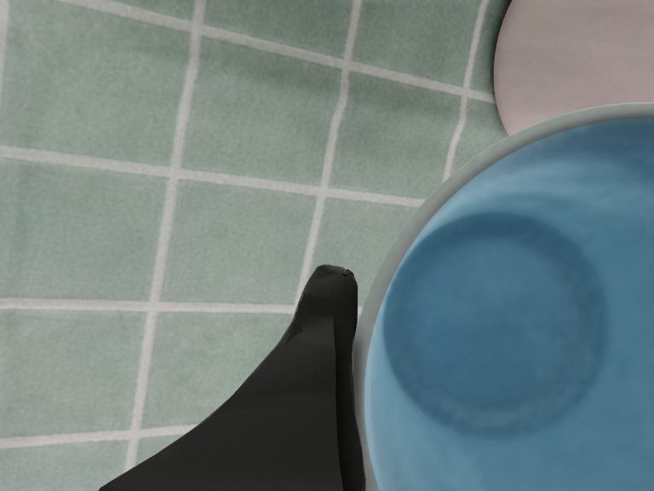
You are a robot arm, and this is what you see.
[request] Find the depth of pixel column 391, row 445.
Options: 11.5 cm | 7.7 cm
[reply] 11.5 cm
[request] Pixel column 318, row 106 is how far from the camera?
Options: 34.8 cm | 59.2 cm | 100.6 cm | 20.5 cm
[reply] 20.5 cm
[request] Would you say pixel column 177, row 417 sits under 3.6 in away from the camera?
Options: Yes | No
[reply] No
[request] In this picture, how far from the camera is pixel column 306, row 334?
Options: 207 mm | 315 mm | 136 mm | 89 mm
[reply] 89 mm
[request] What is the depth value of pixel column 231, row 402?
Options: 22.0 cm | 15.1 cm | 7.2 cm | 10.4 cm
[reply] 7.2 cm
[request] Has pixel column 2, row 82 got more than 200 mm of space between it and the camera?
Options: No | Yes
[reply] No
